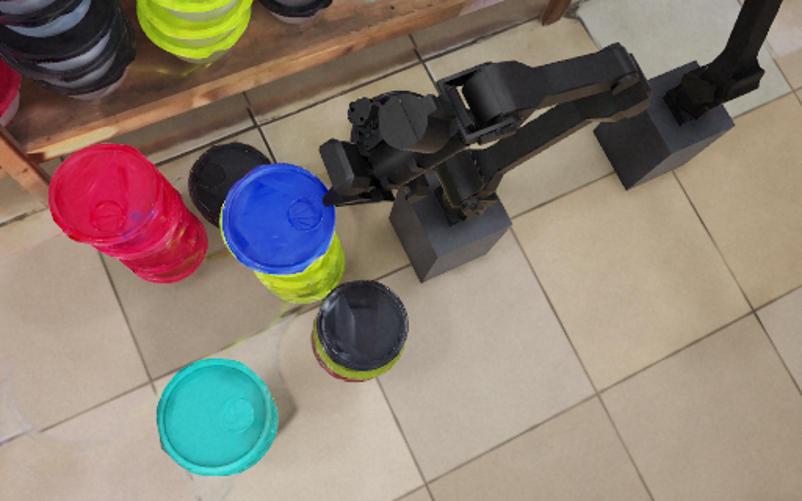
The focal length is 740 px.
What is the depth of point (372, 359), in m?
1.084
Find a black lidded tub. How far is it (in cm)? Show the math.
Position in the image: (83, 39)
Edges: (6, 54), (111, 27)
Apparent span = √((111 - 6)² + (54 - 27)²) = 108 px
Real span ≈ 13.7 cm
Depth = focal length × real span / apparent span = 740 × 13.7 / 108 = 93.9 cm
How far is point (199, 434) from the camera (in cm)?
94.1
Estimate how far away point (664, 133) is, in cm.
129.6
